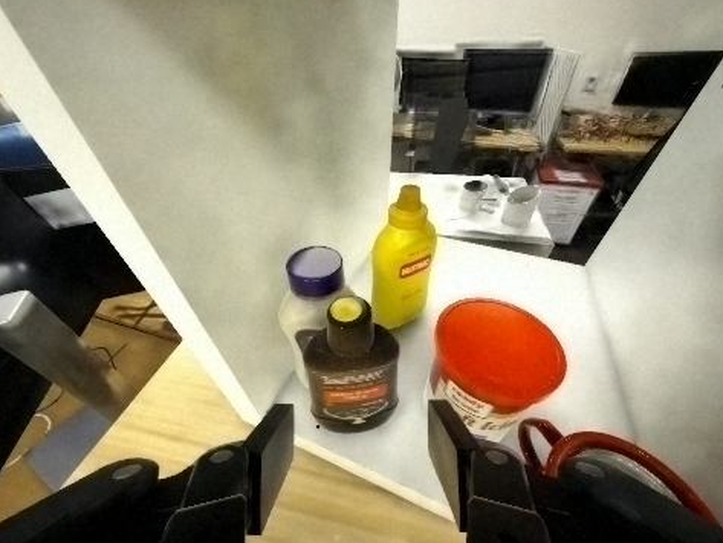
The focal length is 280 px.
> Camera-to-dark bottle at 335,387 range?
around 8.2 inches
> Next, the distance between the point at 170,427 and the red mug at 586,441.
around 15.3 inches
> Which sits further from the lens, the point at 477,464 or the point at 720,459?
the point at 720,459
